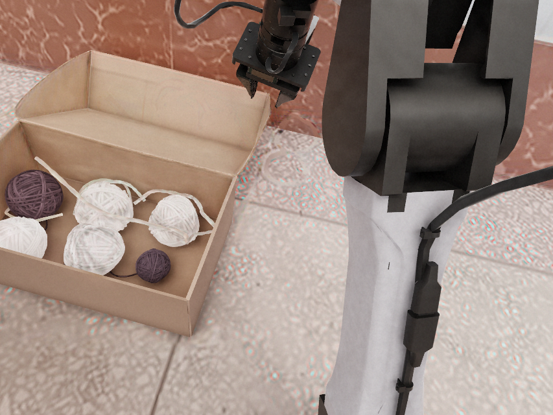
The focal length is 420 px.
**Is the spot at (159, 225) less than 40cm away from where the picture was taken? (yes/no)**
no

**Compute the depth of the white yarn ball seen at (173, 228) in camera coordinates.**
I'd estimate 55.6cm.

**Compare the spot at (184, 384) with the spot at (200, 50): which one is closer to the camera?**
It's the spot at (184, 384).

**Camera distance of the spot at (194, 78)?**
I'd estimate 72.8cm.

